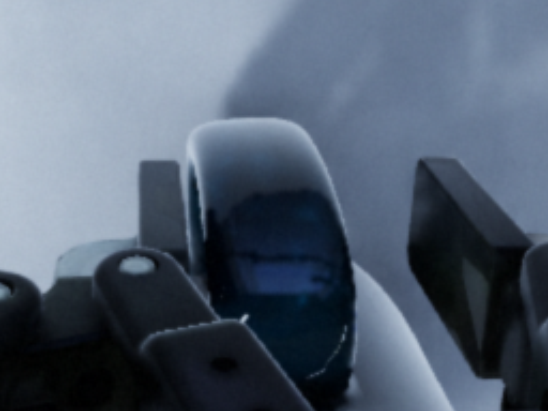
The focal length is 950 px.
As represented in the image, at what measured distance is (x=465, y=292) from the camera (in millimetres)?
152

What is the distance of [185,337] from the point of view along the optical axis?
0.101 meters

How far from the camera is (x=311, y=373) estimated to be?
15.9 cm

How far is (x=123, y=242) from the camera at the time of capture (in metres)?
0.140

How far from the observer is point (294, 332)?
156 millimetres

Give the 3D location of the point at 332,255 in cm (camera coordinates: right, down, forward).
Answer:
(0.9, 0.8, 15.9)

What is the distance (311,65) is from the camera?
22.5 centimetres

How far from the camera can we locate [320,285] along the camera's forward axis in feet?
0.513

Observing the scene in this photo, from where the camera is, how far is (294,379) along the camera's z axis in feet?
0.524

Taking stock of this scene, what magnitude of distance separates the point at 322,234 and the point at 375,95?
7.8 centimetres

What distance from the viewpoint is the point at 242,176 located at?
0.170 metres

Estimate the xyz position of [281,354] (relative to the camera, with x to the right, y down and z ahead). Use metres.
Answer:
(0.001, 0.024, 0.157)

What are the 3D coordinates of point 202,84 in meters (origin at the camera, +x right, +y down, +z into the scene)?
(-0.017, -0.029, 0.223)

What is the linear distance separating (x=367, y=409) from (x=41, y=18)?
112mm

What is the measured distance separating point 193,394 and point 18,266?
0.152 meters
